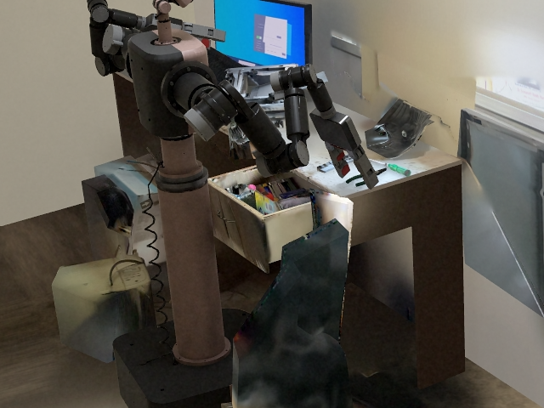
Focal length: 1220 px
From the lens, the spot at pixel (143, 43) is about 3.57m away.
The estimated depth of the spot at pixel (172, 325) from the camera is 4.16m.
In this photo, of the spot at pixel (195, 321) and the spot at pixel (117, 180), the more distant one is the spot at pixel (117, 180).
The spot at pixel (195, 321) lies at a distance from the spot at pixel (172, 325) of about 0.32m.
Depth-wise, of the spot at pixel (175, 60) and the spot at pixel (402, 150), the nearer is the spot at pixel (175, 60).
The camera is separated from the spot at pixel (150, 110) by 3.56m.
